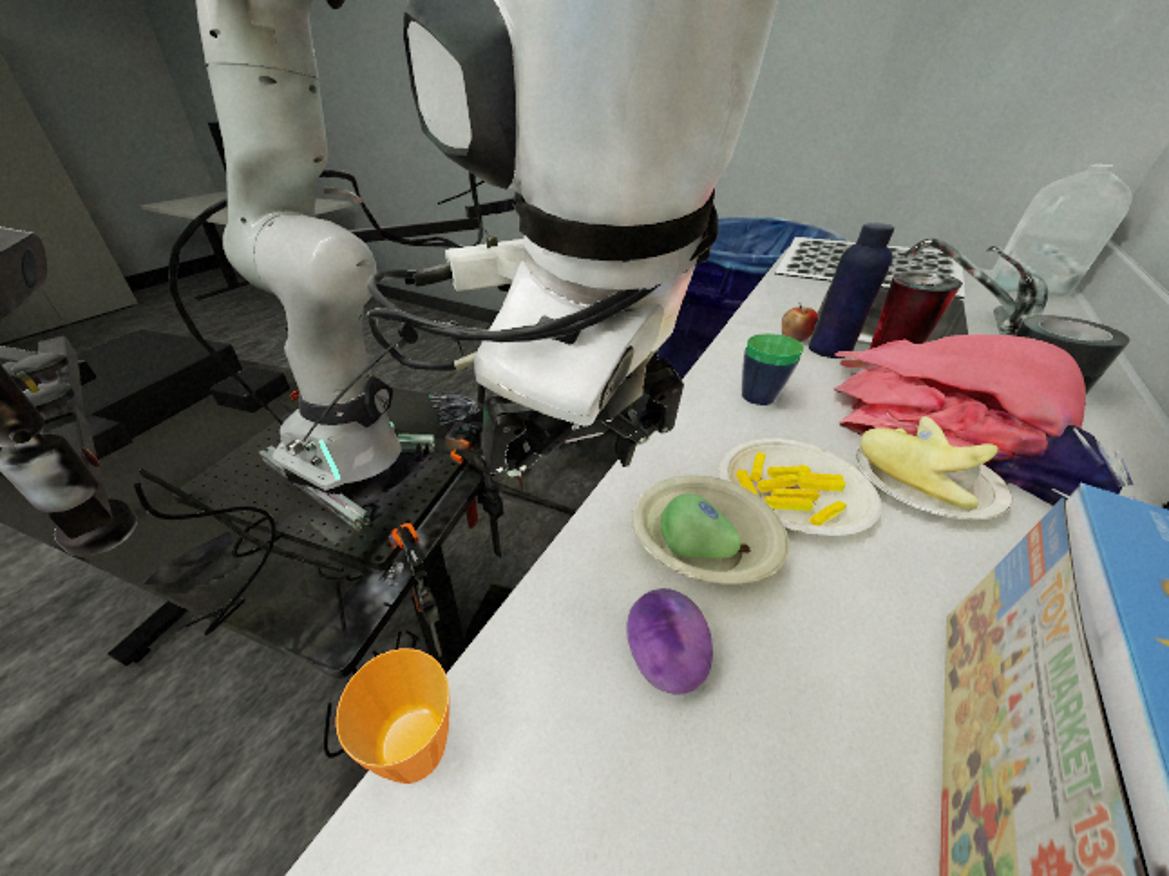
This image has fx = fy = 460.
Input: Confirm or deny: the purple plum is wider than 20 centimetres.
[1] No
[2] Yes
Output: 1
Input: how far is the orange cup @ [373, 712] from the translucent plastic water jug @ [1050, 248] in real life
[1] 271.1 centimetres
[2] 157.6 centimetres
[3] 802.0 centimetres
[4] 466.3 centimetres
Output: 2
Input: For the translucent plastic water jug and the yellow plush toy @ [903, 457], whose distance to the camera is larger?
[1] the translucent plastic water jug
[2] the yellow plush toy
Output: 1
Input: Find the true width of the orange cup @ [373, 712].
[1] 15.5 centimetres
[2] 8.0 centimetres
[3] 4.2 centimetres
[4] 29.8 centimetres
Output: 2
